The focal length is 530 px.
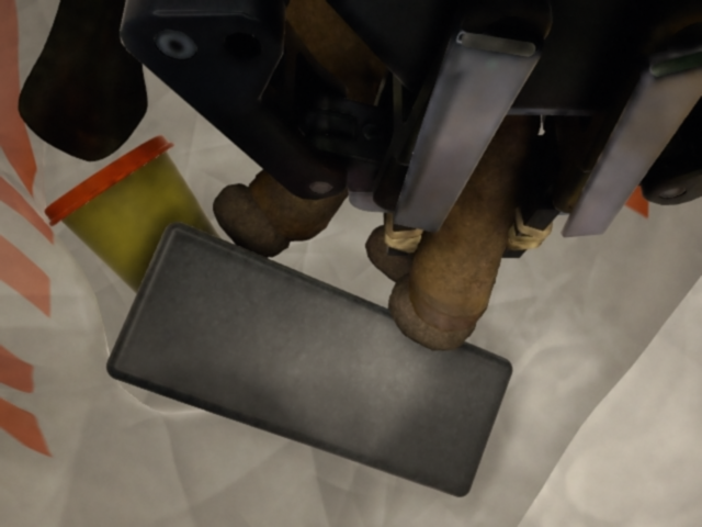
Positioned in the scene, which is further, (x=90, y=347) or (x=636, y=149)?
(x=90, y=347)

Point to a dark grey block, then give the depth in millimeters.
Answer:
(370,407), 170 millimeters

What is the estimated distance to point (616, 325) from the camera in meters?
0.198

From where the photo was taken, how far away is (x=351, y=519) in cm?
18.3

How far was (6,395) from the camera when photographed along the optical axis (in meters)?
0.134

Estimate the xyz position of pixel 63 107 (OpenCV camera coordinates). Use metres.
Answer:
(-0.103, -0.056, 0.190)

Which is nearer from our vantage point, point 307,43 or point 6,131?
point 307,43

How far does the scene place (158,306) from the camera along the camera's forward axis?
6.09 inches

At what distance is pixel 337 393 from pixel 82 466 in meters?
0.074

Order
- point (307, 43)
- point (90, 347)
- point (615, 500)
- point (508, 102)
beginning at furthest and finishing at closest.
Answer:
point (90, 347) > point (307, 43) > point (615, 500) > point (508, 102)

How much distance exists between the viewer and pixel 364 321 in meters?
0.170

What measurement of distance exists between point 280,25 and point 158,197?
11.9 cm

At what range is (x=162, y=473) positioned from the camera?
5.59 inches

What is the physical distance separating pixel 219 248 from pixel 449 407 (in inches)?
3.58

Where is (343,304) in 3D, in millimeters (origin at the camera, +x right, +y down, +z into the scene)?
(-2, 13, 168)

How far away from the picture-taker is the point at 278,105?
0.098m

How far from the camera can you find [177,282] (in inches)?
6.14

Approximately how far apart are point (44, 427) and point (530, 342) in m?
0.170
